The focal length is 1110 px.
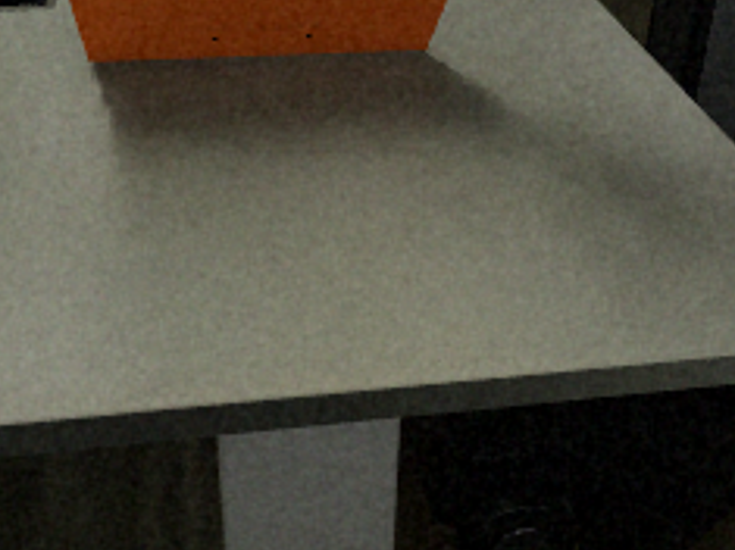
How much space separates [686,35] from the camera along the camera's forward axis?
1404mm

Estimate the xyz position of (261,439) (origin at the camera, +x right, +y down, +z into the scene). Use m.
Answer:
(-0.085, 0.132, 0.893)

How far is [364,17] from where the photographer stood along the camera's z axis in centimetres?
105.3

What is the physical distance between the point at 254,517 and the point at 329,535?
2.85 inches

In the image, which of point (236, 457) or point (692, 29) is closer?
point (236, 457)

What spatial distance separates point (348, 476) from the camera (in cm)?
93.3

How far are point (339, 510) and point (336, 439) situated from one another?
0.274 feet

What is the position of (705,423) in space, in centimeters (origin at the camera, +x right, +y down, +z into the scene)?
(45.3, 19.9, 148.4)

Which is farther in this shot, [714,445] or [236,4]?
[714,445]

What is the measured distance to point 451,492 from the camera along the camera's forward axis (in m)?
1.625

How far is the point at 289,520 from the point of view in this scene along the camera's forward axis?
95.0cm

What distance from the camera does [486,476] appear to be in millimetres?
1444

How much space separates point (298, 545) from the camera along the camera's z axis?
0.970m

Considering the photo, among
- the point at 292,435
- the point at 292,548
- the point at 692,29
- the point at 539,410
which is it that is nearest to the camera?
the point at 292,435

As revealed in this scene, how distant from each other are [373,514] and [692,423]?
0.675 m

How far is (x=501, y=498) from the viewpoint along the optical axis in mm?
1517

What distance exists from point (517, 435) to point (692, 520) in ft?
1.098

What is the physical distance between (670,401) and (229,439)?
824mm

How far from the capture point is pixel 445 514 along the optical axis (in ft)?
5.427

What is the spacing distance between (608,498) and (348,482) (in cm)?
68.5

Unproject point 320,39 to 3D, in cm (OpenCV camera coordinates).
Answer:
(-4.6, -23.3, 109.4)

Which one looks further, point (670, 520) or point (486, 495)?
point (670, 520)

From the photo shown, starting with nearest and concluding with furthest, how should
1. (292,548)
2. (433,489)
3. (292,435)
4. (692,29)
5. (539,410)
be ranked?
(292,435) < (292,548) < (692,29) < (539,410) < (433,489)
